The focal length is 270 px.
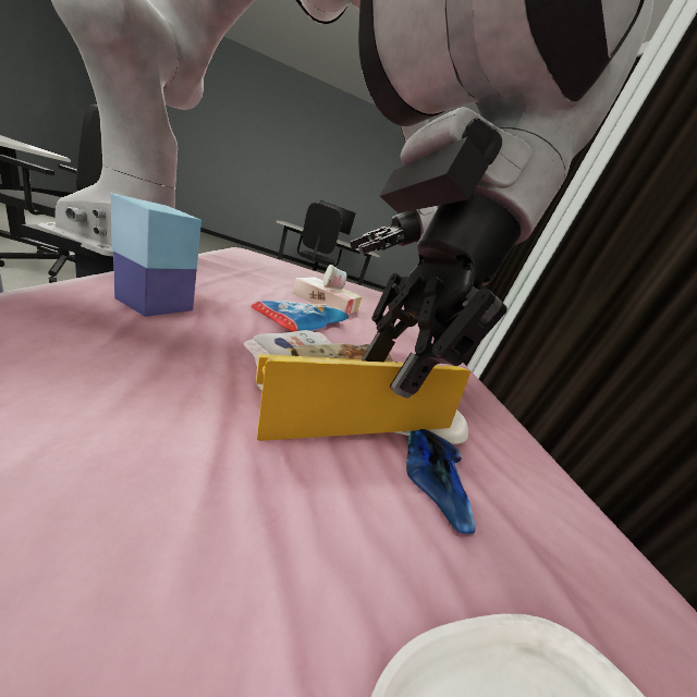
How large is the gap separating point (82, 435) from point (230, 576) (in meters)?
0.147

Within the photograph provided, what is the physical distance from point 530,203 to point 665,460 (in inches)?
25.57

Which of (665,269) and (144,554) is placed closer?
(144,554)

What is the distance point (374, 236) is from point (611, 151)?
550 millimetres

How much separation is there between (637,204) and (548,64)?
0.647 meters

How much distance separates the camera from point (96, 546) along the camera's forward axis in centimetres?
14.1

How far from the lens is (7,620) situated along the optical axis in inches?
4.40

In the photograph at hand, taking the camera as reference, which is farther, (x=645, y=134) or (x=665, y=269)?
(x=645, y=134)

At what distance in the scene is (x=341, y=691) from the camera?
123 millimetres

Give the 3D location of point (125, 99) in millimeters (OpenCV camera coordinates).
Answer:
(-347, -388, 419)

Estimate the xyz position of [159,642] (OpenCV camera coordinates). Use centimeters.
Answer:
(-8.4, 13.0, 11.9)

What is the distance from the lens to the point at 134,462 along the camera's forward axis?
0.186m

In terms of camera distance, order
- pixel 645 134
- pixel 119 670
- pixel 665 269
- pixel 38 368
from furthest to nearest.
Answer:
pixel 645 134 → pixel 665 269 → pixel 38 368 → pixel 119 670

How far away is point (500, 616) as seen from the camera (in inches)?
5.99

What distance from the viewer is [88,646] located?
112mm

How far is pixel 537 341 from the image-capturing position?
707 mm

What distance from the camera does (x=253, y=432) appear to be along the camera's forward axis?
242mm
